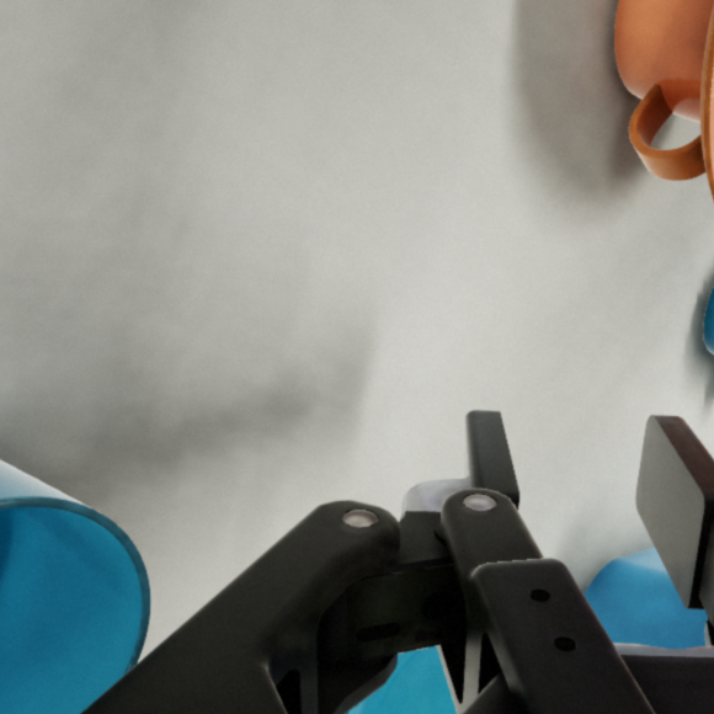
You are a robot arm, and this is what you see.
Could you tell me the side and height adjustment to line the gripper up with the spot at pixel (590, 117)? Give it in centimetres. Answer in JSON. Count left and down as positive. -> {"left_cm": -2.0, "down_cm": -5.8}
How far away is the spot at pixel (320, 232) from the hand's fingertips? Give it in centimetres. Answer in JSON. -> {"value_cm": 7.2}
What forward advance puts the fingertips level with the spot at pixel (590, 117)? Give it in centimetres. Answer in JSON. -> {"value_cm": 10.7}
